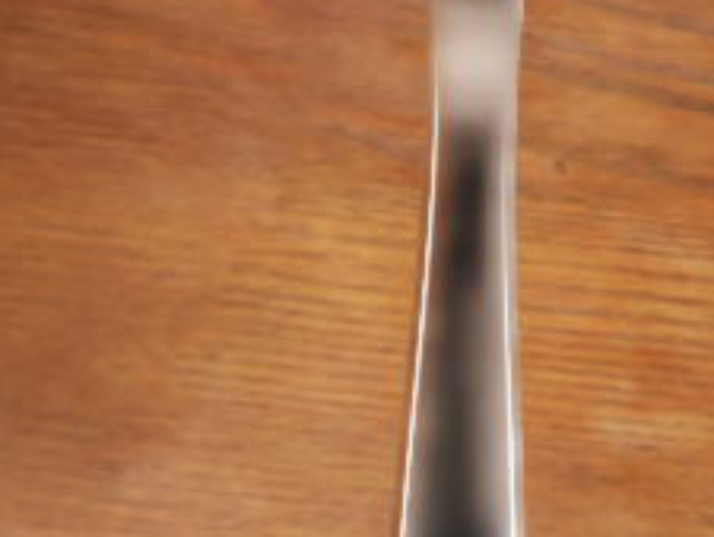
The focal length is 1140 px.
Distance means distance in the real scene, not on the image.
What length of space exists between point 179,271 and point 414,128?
0.036m

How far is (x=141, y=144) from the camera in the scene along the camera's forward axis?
6.16 inches

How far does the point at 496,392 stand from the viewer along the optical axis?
0.260 feet

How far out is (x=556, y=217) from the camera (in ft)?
0.498

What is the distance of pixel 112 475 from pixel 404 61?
67 millimetres

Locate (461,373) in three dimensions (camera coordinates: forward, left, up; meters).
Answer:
(0.079, -0.007, -0.007)

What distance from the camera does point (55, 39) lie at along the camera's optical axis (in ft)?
0.522

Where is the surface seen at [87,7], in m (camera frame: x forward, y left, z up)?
(0.159, 0.036, 0.034)

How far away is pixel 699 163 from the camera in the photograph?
15.2 cm

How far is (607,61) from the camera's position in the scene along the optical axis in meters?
0.154

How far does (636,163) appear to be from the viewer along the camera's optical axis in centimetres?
15.2

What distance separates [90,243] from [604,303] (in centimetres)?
6.8

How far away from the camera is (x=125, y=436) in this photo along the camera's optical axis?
0.151 metres

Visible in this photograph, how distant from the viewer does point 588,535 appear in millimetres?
146

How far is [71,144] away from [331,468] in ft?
0.180

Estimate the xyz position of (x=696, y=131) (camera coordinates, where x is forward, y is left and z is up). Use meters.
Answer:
(0.152, -0.046, 0.019)

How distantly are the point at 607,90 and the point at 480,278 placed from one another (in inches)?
3.28

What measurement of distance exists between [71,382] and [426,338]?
0.085 m
